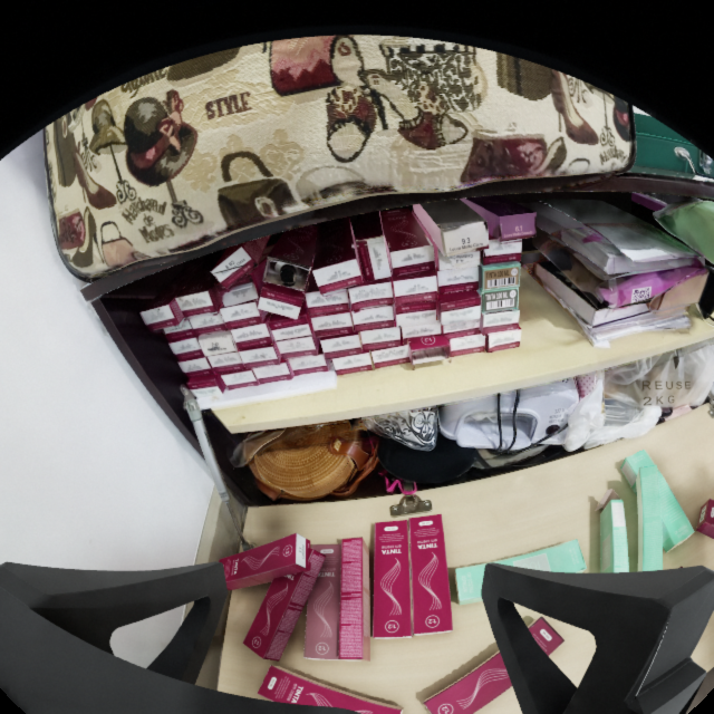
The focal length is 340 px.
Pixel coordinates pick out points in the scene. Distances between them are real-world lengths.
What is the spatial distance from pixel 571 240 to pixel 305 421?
43.0 centimetres

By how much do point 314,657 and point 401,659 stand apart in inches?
4.26

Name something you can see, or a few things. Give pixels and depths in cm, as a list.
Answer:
- white paper sheets (308, 386): 41.7 cm
- round woven bag (317, 452): 51.5 cm
- magenta box (434, 592): 34.2 cm

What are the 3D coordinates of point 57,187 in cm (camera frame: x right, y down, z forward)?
(-28.5, -16.1, 19.9)

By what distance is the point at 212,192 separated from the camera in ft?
0.60

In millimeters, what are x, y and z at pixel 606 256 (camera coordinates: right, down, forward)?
(297, -120, 310)

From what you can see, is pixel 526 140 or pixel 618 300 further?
pixel 618 300

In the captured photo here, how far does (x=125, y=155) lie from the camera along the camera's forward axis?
15.7 cm

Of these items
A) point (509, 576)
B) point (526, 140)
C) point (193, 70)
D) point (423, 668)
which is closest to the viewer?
point (509, 576)

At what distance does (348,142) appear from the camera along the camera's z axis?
16.2 centimetres

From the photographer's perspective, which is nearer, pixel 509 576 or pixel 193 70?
pixel 509 576

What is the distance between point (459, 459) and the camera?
1.590 feet

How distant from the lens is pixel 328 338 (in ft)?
1.32

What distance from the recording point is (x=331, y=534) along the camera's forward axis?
47.2cm

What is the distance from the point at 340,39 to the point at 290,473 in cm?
52.8

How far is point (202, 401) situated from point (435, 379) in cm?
31.8

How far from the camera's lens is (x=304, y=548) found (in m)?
0.39

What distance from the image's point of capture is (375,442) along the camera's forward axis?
51.9cm
